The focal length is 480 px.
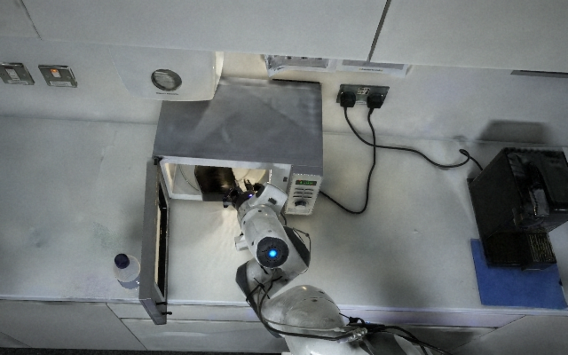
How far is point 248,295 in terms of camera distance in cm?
100.0

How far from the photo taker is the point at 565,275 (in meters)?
1.402

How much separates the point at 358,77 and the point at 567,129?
75.9 centimetres

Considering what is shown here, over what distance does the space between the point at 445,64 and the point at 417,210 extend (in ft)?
2.182

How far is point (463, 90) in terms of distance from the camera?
139.1 centimetres

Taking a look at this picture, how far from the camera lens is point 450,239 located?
56.25 inches

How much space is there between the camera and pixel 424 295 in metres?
1.334

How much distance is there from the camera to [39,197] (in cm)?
138.1

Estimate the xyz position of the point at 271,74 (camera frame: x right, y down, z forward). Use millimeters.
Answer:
(-35, -278, 1288)

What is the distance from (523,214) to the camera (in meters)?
1.237

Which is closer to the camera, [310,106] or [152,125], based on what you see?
[310,106]

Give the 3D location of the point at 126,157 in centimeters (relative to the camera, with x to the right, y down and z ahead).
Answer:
(-48.8, -6.2, 147.1)

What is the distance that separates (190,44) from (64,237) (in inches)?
30.21

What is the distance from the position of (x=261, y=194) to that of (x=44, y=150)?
30.91 inches

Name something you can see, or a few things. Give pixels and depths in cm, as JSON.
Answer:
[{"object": "power cord", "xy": [468, 155], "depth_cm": 149.1}, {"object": "black coffee machine", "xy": [532, 199], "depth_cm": 122.1}, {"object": "blue mat", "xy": [498, 287], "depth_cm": 136.1}, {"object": "silver microwave", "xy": [260, 106], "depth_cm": 129.4}]

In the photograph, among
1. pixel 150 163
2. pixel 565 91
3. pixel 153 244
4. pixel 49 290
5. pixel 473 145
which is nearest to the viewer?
pixel 153 244

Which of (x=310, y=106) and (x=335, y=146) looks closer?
(x=310, y=106)

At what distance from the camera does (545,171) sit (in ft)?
4.225
